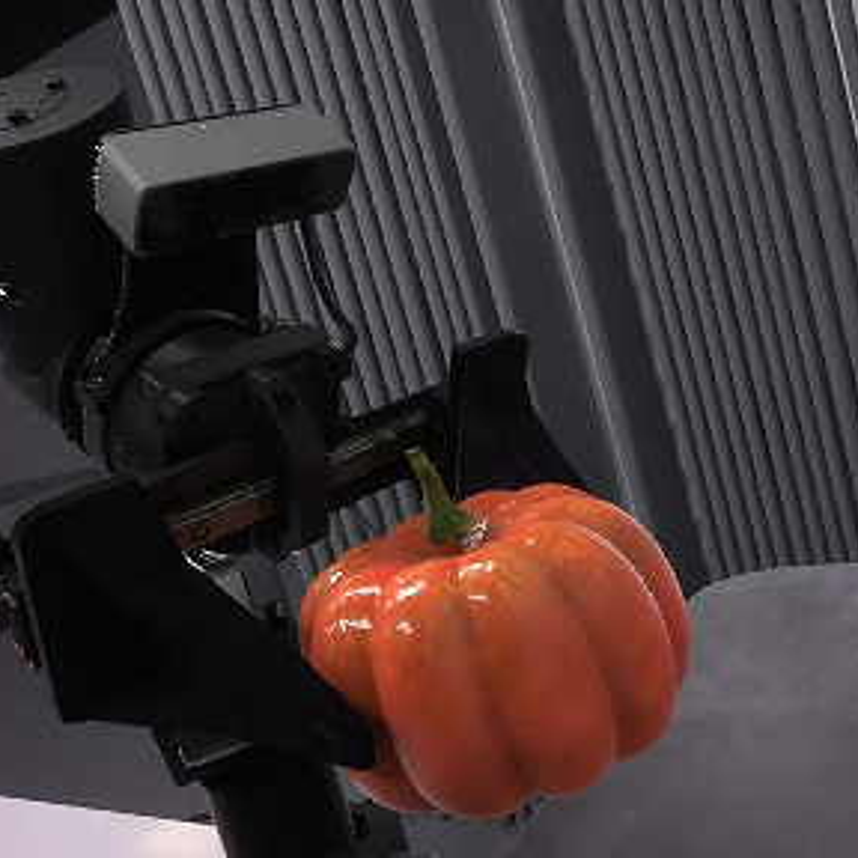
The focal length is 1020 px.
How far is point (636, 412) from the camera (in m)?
1.48
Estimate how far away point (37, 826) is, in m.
0.63
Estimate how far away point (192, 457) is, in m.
0.27
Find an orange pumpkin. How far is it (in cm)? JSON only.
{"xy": [573, 600], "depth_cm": 19.5}
